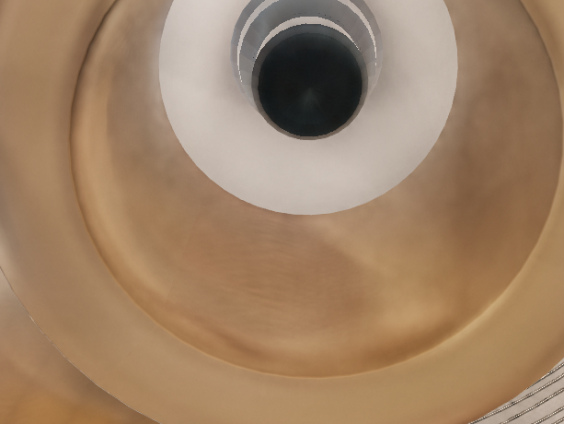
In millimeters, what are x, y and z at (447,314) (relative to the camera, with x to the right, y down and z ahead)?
(17, 10, 81)

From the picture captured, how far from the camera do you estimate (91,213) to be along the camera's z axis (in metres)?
0.076

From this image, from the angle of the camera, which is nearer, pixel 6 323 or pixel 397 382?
pixel 397 382

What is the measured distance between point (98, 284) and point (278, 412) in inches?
0.86

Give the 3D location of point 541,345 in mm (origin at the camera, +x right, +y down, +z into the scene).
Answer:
(25, 13, 77)

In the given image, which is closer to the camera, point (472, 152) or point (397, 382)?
point (397, 382)

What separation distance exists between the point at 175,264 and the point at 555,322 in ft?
0.134

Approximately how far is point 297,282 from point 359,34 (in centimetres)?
4.4

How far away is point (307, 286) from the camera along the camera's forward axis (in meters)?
0.099

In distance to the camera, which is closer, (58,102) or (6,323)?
(58,102)

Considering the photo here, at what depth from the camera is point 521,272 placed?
0.244 ft

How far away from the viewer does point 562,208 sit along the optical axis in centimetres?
7.2

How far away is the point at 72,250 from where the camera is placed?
74 millimetres

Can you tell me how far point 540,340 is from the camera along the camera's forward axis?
77 mm

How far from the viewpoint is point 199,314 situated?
0.084 m

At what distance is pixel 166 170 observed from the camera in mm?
107

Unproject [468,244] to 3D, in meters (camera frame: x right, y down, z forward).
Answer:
(0.021, 0.004, 0.088)

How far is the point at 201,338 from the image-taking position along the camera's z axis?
0.262ft

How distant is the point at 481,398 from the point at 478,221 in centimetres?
2.0

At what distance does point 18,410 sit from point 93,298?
3.2cm
